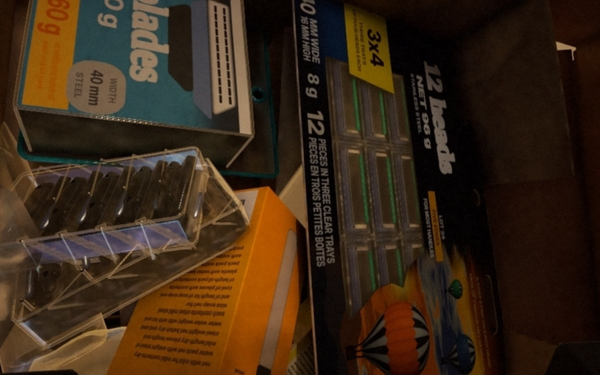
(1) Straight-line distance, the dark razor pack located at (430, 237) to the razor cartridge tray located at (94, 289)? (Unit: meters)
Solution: My estimate is 0.155 m.
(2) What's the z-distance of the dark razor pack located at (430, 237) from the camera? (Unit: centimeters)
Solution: Maybe 20.1 cm.
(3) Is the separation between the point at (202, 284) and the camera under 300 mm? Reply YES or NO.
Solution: YES
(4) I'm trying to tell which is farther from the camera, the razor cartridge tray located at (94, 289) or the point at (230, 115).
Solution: The point at (230, 115) is more distant.
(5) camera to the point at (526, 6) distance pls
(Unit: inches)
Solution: Close to 7.8 in.
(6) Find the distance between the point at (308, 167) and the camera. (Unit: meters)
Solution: 0.167 m.
